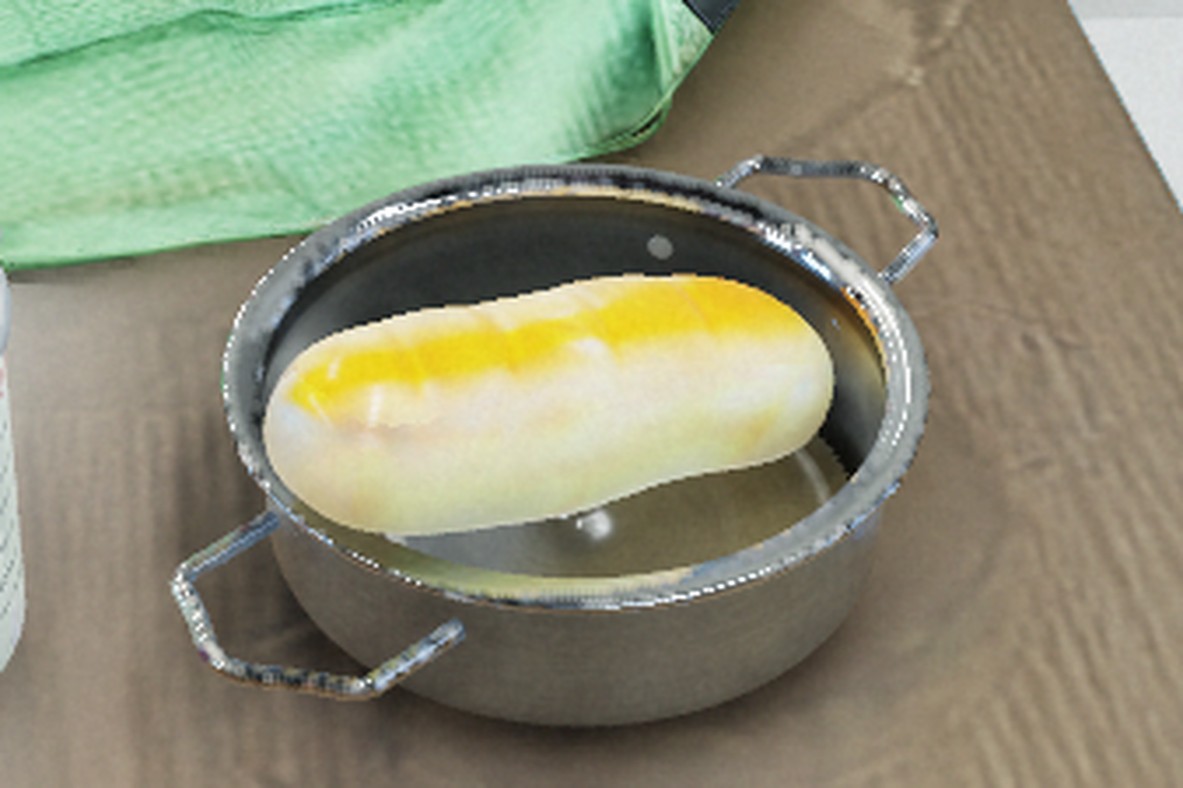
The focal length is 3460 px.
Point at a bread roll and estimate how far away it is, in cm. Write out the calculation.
Position in the image: (596, 358)
Opposite edges: (528, 294), (568, 514)
Apparent size = √((568 - 528)² + (514 - 294)²) = 224 px
Physical size ≈ 3.1 cm
Depth = focal length × physical size / apparent size = 3460 × 3.1 / 224 = 47.9 cm
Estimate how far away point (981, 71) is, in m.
0.602
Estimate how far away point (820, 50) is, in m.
0.611
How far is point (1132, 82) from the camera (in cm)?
184.6
